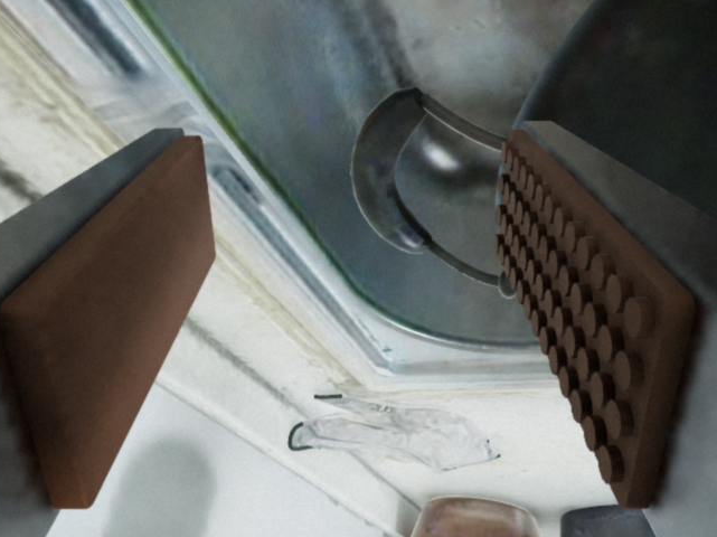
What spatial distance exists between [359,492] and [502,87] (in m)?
0.41

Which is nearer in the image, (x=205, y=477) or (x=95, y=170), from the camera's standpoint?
(x=95, y=170)

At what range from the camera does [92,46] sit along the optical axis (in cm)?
22.8

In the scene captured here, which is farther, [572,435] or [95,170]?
[572,435]

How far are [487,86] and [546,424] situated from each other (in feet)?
0.83

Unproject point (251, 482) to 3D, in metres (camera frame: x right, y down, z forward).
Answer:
(-0.084, 0.166, 0.494)

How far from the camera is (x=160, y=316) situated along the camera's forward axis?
7.3cm

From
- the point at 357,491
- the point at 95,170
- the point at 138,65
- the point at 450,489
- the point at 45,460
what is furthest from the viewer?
the point at 450,489

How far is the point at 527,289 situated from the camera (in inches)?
3.24

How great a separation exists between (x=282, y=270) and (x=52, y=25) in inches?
6.44

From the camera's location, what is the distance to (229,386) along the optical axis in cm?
45.0

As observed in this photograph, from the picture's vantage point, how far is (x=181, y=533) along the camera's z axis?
418mm

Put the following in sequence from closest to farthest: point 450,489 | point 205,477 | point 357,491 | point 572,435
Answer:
point 205,477
point 572,435
point 357,491
point 450,489

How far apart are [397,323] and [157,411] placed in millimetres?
165

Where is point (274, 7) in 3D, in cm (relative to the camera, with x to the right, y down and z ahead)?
(-4.1, -12.9, 31.0)

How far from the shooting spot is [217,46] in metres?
0.27

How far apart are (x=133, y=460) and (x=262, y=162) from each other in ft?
0.70

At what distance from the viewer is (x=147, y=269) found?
69mm

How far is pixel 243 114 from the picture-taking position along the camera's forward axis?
27.8 centimetres

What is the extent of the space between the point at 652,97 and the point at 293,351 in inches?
12.23

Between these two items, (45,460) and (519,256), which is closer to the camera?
(45,460)

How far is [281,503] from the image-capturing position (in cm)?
53.0

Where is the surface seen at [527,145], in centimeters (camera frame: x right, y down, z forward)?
(2.2, -1.6, 8.4)
